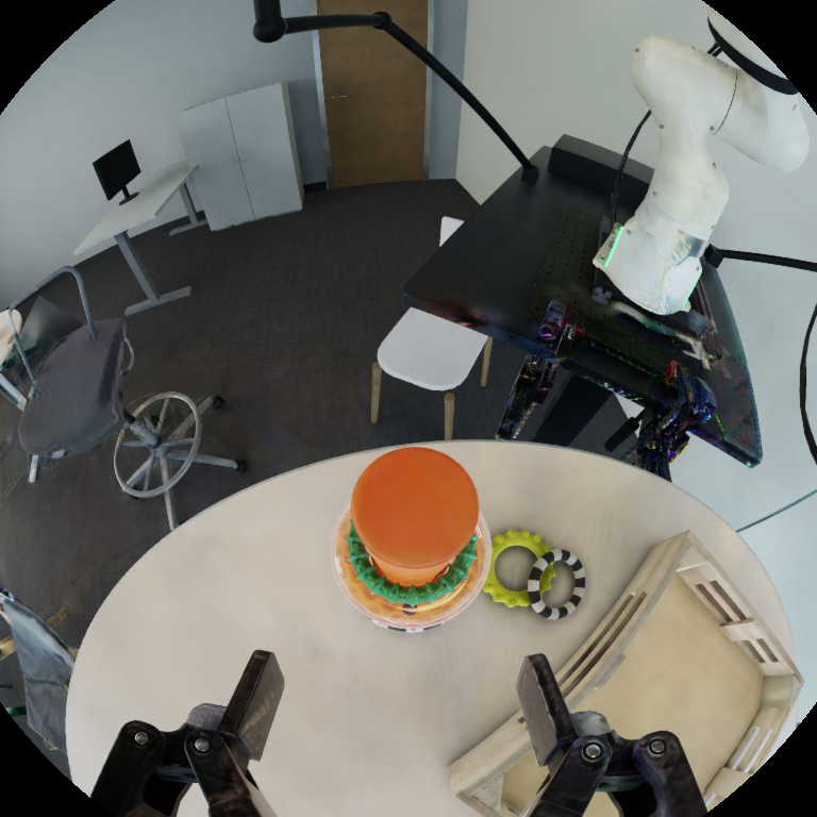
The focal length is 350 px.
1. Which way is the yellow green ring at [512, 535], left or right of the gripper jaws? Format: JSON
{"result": "right"}
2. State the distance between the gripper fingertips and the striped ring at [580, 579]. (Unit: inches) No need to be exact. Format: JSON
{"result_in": 8}
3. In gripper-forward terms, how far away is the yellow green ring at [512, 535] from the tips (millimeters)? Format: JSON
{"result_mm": 156}
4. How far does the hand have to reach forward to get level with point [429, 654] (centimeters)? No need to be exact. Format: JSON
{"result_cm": 10}
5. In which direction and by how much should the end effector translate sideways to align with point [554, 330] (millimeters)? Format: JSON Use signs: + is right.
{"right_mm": 174}
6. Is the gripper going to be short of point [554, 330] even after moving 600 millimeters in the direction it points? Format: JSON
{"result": false}
